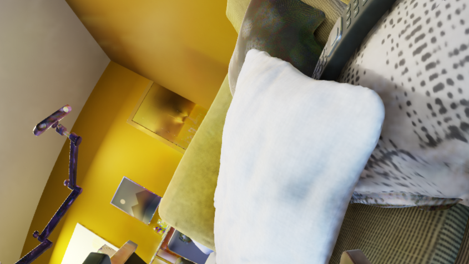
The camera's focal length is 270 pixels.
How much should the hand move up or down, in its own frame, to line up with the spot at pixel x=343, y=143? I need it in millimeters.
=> Up 40 mm
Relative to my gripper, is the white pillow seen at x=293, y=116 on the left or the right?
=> Right
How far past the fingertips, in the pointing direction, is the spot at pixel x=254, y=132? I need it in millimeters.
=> About 98 mm
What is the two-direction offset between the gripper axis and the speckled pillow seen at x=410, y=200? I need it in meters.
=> Right 0.194 m, down 0.042 m
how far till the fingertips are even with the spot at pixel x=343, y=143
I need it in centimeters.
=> About 3.1 cm
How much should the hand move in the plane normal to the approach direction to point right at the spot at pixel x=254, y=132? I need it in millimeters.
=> Right 21 mm, up 33 mm
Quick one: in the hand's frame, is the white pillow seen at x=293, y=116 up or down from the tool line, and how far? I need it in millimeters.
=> Up 48 mm
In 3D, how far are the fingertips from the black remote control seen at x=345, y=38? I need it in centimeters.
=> About 19.8 cm
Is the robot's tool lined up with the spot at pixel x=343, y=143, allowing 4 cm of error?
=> No
